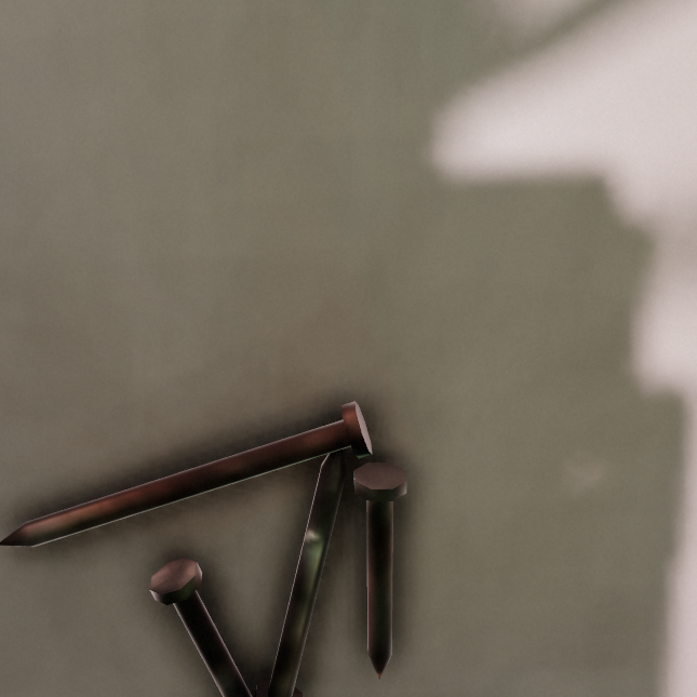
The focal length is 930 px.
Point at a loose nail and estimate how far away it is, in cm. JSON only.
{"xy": [215, 480], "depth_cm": 10.1}
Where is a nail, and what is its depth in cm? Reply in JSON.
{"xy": [377, 479], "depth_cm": 10.1}
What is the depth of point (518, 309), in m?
0.100
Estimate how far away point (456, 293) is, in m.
0.099
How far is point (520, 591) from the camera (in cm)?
10.9
